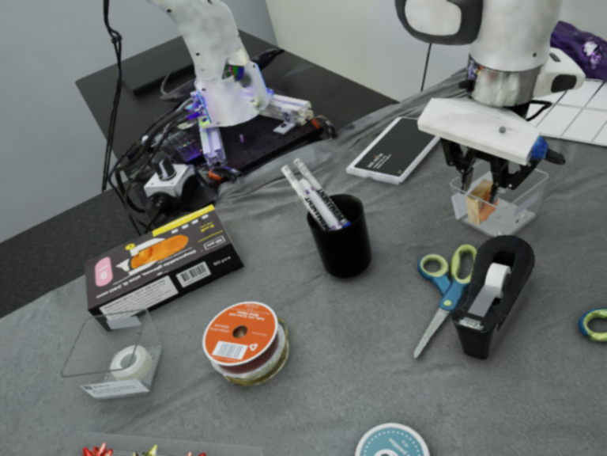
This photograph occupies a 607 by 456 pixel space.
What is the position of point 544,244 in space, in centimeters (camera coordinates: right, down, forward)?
(34.5, 2.3, 72.7)

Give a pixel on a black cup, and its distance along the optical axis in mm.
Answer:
[355, 246], 720 mm

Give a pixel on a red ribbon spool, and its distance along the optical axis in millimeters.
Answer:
[239, 342], 636 millimeters

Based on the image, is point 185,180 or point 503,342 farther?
point 185,180

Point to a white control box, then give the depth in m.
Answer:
(162,193), 1.026 m

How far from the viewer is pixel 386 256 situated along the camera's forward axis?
783mm

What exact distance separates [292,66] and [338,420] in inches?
43.72

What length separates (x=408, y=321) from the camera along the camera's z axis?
2.235 feet

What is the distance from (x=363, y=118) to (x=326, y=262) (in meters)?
0.48

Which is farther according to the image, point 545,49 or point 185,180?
point 185,180

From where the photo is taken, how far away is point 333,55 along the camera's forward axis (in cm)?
225.2

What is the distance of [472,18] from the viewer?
53.9cm

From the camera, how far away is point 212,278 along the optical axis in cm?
83.4

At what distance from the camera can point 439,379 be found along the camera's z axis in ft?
1.98

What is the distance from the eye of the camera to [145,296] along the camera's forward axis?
2.629 feet

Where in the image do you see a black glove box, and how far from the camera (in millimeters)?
(211,251), 806 millimeters

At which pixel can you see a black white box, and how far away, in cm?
(407, 145), 97.1 cm

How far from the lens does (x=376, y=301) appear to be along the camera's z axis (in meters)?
0.72

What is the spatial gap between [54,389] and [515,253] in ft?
2.21

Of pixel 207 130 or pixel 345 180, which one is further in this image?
pixel 207 130

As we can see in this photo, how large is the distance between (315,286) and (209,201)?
0.36m

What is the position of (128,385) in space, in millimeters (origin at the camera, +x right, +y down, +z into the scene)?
(-231, 208, 670)

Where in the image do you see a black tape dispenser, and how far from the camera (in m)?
[494, 279], 0.620 m
